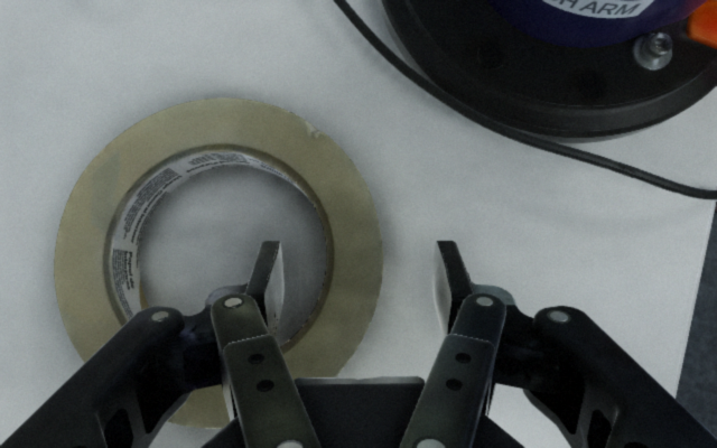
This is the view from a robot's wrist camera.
Query: How far should the fingers shift up or down, in the wrist frame, to be in line with point x=605, y=140?
[1] down: 3.3 centimetres
[2] up: 3.3 centimetres
Result: 2
Query: How far left/right, up/down and in/out from the fingertips is point x=288, y=30?
[1] left: 3.0 centimetres, down: 7.3 centimetres, forward: 6.8 centimetres
[2] left: 3.0 centimetres, up: 7.3 centimetres, forward: 6.8 centimetres
[3] right: 3.0 centimetres, down: 7.3 centimetres, forward: 6.8 centimetres
[4] right: 3.0 centimetres, up: 7.3 centimetres, forward: 6.8 centimetres
Result: 2
Query: Distance between end-effector fingertips and point x=259, y=193?
[1] 38.5 centimetres
[2] 5.3 centimetres
[3] 19.9 centimetres
[4] 10.3 centimetres
Result: 2
